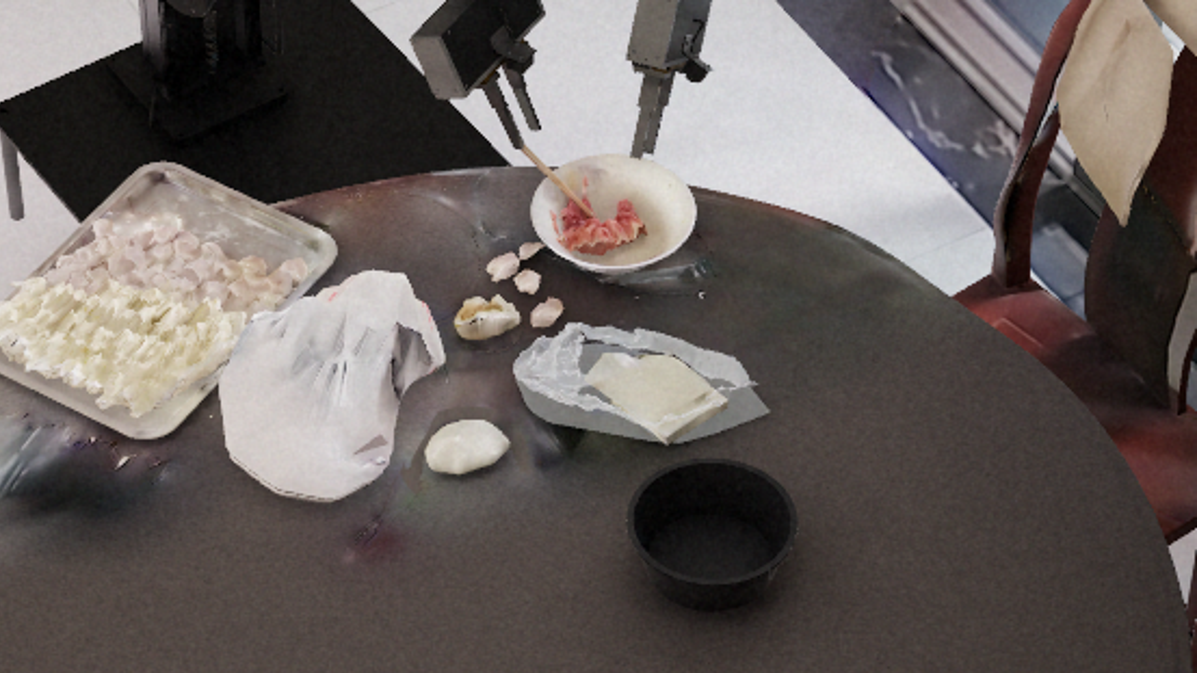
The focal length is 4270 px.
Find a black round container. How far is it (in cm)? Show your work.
Location: (700, 546)
Endpoints: (681, 461), (751, 601)
Size in pixels = sqrt((751 - 681)**2 + (601 - 461)**2) = 157 px
Physical size ~ 16.5 cm
Depth = focal length * physical size / size in pixels = 4270 * 16.5 / 157 = 448.8 cm
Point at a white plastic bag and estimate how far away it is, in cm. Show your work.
Location: (319, 420)
Endpoints: (243, 331), (396, 415)
Size in pixels = sqrt((396 - 243)**2 + (415 - 331)**2) = 175 px
Physical size ~ 18.8 cm
Depth = focal length * physical size / size in pixels = 4270 * 18.8 / 175 = 458.7 cm
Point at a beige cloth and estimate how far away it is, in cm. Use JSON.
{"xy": [1120, 83], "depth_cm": 473.0}
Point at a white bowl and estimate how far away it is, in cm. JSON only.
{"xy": [635, 182], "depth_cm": 467.4}
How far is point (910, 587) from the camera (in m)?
4.31
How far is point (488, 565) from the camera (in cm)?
435.1
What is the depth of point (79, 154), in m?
5.39
